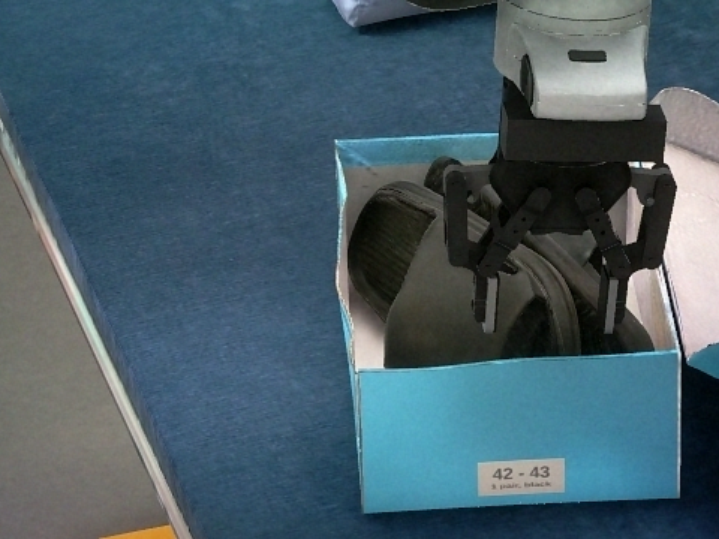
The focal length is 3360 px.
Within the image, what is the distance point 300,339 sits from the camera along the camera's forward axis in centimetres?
220.4

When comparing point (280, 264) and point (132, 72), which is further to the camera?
point (132, 72)

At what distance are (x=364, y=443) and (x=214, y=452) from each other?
0.444ft

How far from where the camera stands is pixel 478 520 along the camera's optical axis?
202.5cm

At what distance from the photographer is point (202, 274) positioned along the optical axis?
227.7 cm

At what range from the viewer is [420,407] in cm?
199.5

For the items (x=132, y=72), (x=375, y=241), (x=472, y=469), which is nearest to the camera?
(x=472, y=469)

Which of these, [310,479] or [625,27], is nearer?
[625,27]

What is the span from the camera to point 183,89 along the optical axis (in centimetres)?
250.0

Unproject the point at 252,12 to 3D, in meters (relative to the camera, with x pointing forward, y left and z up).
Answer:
(2.599, 0.083, 0.199)

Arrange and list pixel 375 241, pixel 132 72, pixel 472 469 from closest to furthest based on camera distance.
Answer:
1. pixel 472 469
2. pixel 375 241
3. pixel 132 72

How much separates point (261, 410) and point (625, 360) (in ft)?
0.879

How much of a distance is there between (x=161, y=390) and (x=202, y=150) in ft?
1.010

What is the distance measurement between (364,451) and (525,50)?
274 mm

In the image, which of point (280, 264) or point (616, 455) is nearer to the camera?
point (616, 455)

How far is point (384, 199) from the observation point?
2.209m

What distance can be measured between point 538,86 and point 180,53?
730 mm

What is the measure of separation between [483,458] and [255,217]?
38.4 centimetres

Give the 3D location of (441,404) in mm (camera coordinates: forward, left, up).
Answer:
(1996, -49, -81)

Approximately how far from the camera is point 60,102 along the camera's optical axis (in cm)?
249.1

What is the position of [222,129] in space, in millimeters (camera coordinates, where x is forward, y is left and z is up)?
(2446, 100, 102)

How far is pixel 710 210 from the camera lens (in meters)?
2.174

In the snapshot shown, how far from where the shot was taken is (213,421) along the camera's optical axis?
2.127 metres
